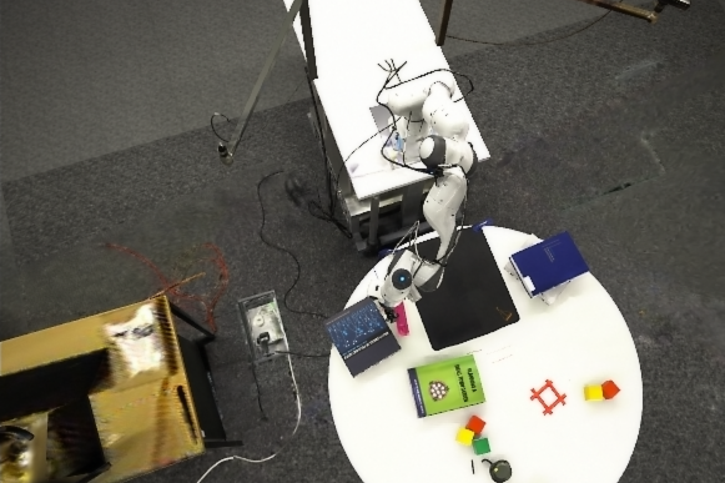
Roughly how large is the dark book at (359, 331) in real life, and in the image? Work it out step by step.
Physical span: about 23.9 cm
Opposite edges: (345, 308), (378, 364)
Span in the image = sqrt((378 - 345)^2 + (364 - 308)^2) = 65 px
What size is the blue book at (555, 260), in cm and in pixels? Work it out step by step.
Physical span: about 26.5 cm
Opposite edges: (519, 277), (578, 250)
Span in the image = sqrt((578 - 519)^2 + (277 - 250)^2) = 65 px
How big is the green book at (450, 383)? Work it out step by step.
Physical span: about 25.8 cm
Opposite edges: (411, 393), (480, 377)
Span in the image = sqrt((480 - 411)^2 + (393 - 377)^2) = 71 px
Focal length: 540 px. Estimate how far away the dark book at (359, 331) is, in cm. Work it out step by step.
Distance from the camera = focal length * physical span / span in the image = 540 * 23.9 / 65 = 198.6 cm
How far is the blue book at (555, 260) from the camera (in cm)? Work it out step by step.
Distance from the camera = focal length * physical span / span in the image = 540 * 26.5 / 65 = 220.2 cm
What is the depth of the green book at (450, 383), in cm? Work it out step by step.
Distance from the camera = focal length * physical span / span in the image = 540 * 25.8 / 71 = 196.2 cm
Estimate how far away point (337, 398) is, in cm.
197.8
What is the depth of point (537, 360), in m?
2.068
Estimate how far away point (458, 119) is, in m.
1.741
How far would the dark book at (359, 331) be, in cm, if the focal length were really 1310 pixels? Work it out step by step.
Distance from the camera = focal length * physical span / span in the image = 1310 * 23.9 / 65 = 481.7 cm
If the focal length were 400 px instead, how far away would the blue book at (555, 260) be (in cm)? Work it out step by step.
Distance from the camera = focal length * physical span / span in the image = 400 * 26.5 / 65 = 163.1 cm
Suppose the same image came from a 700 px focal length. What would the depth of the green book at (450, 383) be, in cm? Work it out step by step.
Distance from the camera = focal length * physical span / span in the image = 700 * 25.8 / 71 = 254.4 cm
